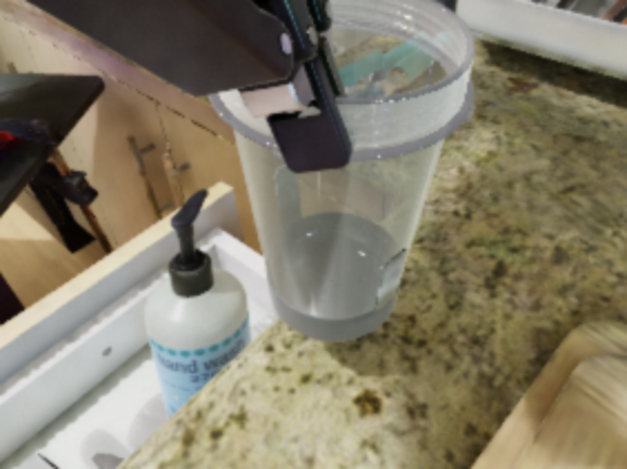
How far back is the spot at x=3, y=30 relative to the spot at x=303, y=30, as seen by the camera in mm?
880 millimetres
Report the depth value at the spot at x=476, y=76. In mm, please.
536 millimetres
Depth reading at the spot at x=150, y=445 in mm?
291 millimetres
Depth-wise, the spot at x=625, y=185 or the spot at x=434, y=412: which comes first?
the spot at x=434, y=412
Estimate depth: the spot at x=610, y=52. In mm, please.
425 millimetres
